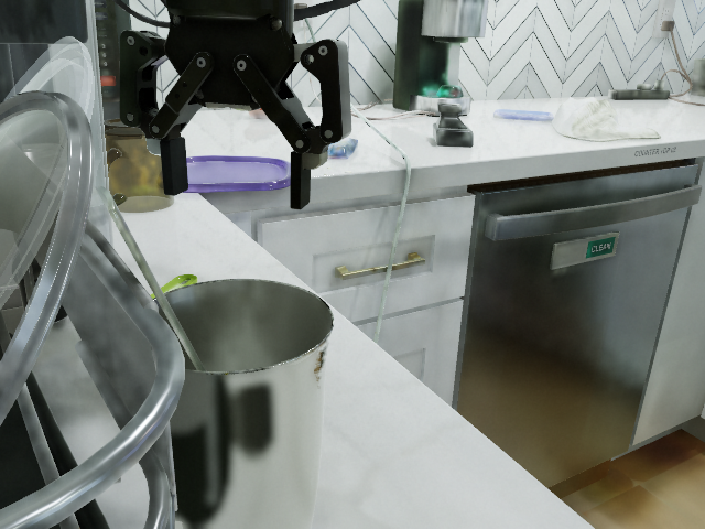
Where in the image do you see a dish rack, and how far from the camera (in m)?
(134, 396), 0.183 m

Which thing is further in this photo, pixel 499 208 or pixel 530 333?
pixel 530 333

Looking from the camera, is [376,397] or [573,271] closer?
[376,397]

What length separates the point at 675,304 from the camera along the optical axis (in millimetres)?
1439

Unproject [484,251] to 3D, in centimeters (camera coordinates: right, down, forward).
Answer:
(23.1, -2.2, 105.4)

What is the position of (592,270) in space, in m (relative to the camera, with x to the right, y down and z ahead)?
(0.489, 0.012, 1.227)

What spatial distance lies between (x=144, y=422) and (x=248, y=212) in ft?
2.378

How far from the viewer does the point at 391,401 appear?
33.2 cm

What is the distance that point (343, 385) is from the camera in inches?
13.61

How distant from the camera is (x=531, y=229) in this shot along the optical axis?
1042 mm

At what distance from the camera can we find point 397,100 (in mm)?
1485

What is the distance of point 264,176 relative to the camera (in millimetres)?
786

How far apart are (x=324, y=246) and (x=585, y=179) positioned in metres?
0.553

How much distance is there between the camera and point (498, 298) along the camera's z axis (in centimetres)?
111.4

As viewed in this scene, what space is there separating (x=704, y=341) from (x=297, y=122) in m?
1.566

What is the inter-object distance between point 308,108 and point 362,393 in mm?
1213

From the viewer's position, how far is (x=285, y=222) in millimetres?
832

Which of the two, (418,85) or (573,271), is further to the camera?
(418,85)
